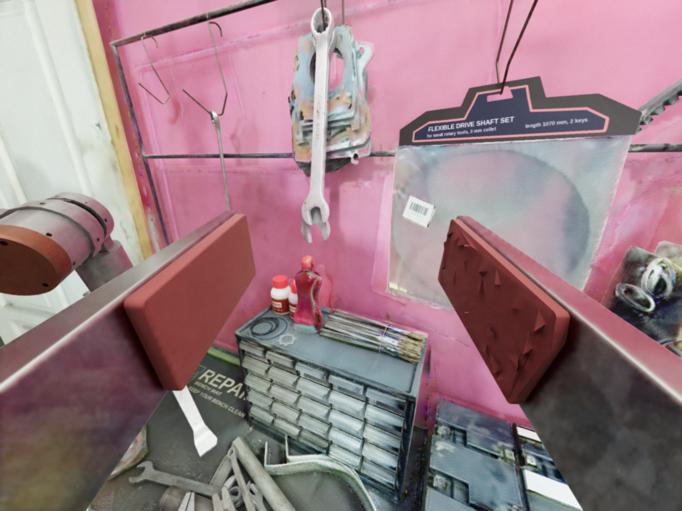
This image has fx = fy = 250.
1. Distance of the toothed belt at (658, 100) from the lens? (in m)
Approx. 0.206m.
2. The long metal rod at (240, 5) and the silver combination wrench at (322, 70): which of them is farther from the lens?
The long metal rod.
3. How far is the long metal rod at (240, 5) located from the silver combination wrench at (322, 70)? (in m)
Approx. 0.196m.
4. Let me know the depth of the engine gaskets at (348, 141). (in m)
Approx. 0.324m.
